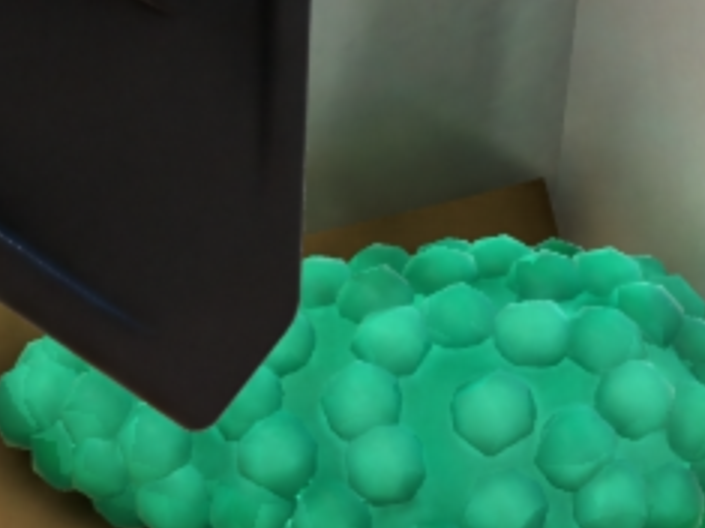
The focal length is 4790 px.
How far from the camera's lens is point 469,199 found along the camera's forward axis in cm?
55.4

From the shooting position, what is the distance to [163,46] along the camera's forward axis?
330 mm

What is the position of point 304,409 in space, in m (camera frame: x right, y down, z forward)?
(-0.005, 0.015, 0.508)

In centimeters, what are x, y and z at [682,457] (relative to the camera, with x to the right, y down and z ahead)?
(3.5, 2.1, 50.8)

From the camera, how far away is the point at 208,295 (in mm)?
342

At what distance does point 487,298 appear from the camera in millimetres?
512

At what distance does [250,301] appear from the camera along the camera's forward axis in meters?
0.345

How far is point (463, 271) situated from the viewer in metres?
0.516

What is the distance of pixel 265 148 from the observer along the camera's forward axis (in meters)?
0.339

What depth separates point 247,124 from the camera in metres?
0.337

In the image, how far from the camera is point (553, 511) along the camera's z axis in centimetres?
50.4
